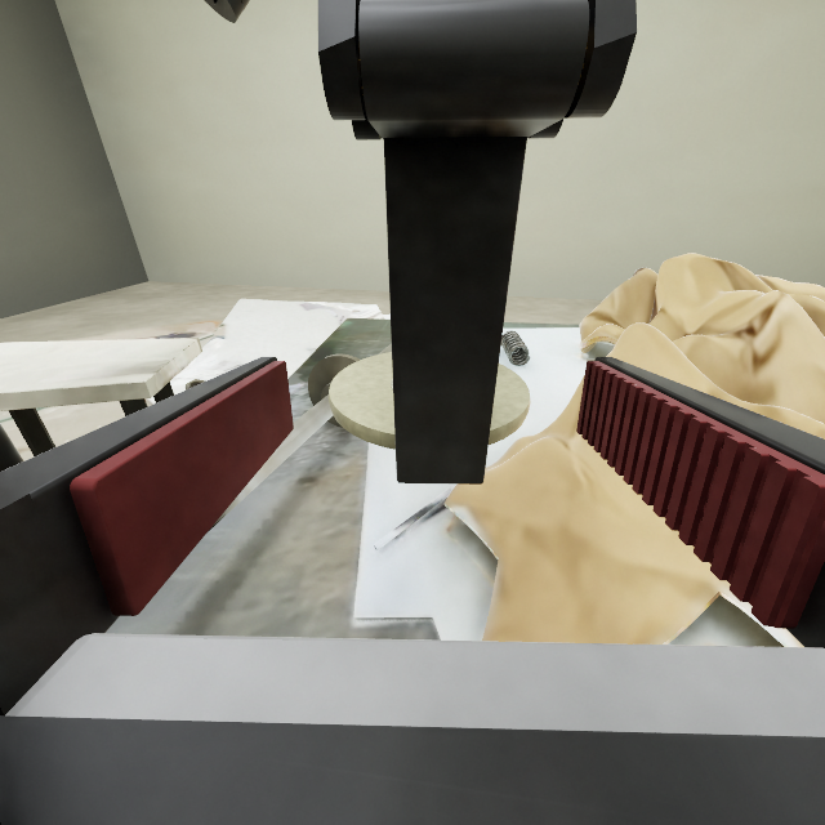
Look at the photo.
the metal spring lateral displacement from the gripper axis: 10 cm right.
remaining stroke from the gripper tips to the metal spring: 34 cm.
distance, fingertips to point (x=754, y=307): 33 cm.
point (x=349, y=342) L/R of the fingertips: Left.
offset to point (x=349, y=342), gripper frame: 10 cm left, then 6 cm down, then 41 cm forward.
